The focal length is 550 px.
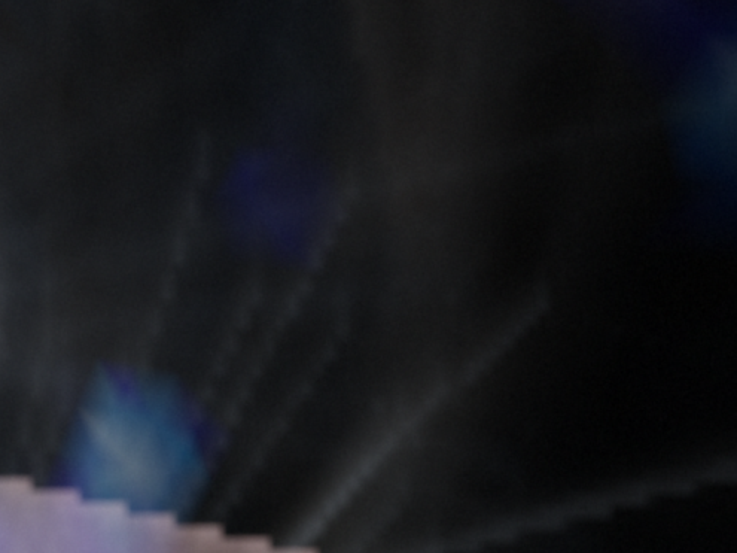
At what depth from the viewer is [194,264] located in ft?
0.802

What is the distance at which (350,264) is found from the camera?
0.771 feet

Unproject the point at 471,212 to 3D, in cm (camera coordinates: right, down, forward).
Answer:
(4.0, -2.7, 22.3)

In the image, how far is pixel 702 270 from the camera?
8.56 inches

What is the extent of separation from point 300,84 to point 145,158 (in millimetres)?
78

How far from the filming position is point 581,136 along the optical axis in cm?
21.1

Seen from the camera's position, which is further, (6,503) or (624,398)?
(6,503)

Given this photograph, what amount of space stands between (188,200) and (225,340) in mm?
66

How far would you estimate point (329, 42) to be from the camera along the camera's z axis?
0.702 ft

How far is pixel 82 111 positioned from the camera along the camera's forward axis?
0.235 m

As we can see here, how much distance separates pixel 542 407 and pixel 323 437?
0.095 meters

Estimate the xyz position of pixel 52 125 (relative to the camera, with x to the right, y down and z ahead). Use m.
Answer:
(-0.146, -0.070, 0.238)

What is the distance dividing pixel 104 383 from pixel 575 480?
0.710 feet

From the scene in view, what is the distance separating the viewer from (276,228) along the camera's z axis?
0.773 feet

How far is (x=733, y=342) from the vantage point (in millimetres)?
222

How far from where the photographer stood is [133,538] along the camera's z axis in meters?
0.284

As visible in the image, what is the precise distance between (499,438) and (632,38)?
165 mm

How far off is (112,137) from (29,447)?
0.547 feet

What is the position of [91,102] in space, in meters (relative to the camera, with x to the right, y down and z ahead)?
(-0.126, -0.079, 0.233)
